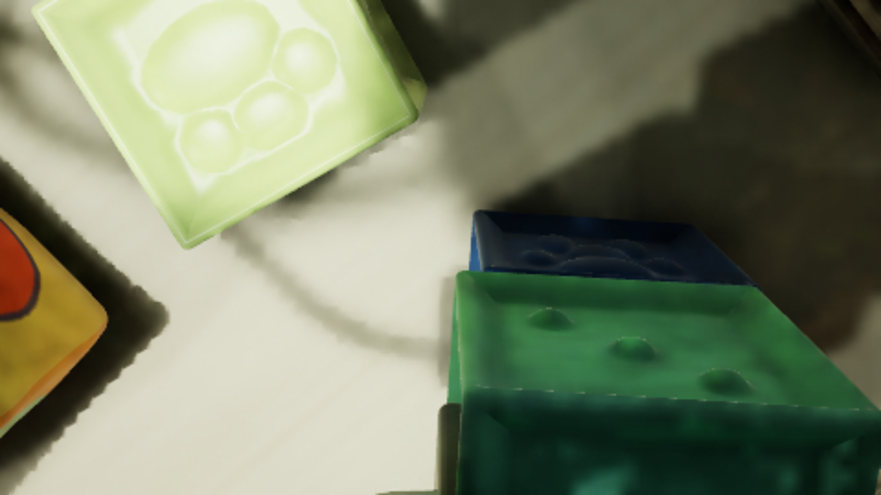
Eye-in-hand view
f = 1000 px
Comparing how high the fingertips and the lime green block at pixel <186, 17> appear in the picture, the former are lower.
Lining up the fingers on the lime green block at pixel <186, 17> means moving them 76 millimeters left and 70 millimeters up.
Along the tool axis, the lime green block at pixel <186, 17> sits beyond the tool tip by 38 millimeters.
